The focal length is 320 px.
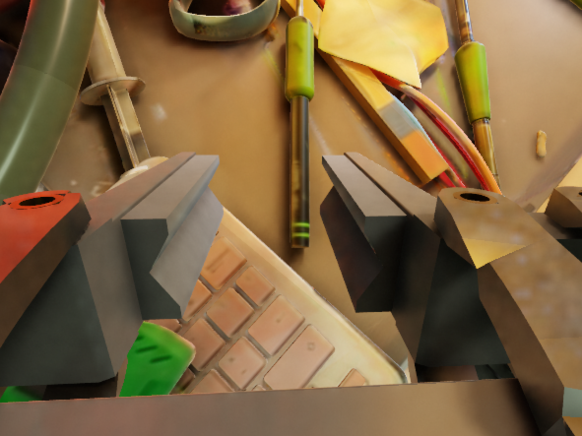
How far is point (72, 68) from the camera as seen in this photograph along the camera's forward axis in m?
0.11

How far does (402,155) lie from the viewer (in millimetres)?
159

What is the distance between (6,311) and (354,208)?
0.174ft

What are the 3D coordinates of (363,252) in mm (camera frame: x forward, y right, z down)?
(69, 16, 8)

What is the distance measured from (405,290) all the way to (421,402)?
0.04 meters

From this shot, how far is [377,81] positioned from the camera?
0.528 feet

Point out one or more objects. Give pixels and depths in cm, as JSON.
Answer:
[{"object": "syringe", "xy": [104, 51], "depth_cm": 14.7}, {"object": "flat orange bar", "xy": [395, 125], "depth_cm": 15.6}, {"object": "greenish-grey ring", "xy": [209, 31], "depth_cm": 16.1}, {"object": "pale yellow wipe", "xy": [358, 13], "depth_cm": 16.3}]

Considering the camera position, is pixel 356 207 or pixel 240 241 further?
pixel 240 241

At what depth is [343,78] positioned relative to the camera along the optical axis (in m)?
0.17

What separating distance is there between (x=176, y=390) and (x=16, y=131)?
102 millimetres

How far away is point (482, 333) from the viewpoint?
0.165 feet

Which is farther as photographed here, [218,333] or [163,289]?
[218,333]

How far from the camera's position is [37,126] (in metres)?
0.10

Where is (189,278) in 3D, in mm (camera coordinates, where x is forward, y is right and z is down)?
(69, -22, 13)

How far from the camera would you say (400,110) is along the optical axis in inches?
6.22

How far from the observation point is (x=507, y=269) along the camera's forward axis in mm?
28

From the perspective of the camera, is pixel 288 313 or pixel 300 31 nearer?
pixel 288 313

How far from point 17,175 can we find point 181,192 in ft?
0.23
